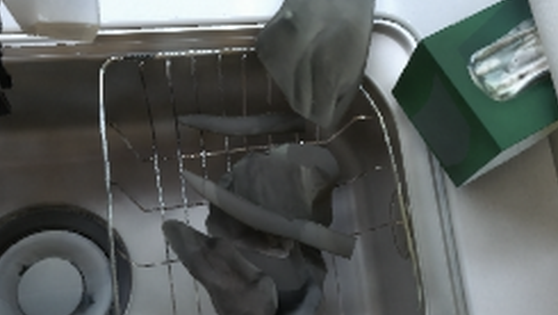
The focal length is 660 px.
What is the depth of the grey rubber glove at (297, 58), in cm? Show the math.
Physical size ≈ 11.8 cm
Endpoints: (259, 31), (354, 98)
Apparent size = sqrt((354 - 259)^2 + (98 - 31)^2) = 116 px
Depth = focal length * physical size / apparent size = 660 * 11.8 / 116 = 67.1 cm
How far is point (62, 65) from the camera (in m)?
0.655
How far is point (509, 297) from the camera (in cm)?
62.6
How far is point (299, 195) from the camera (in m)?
0.703
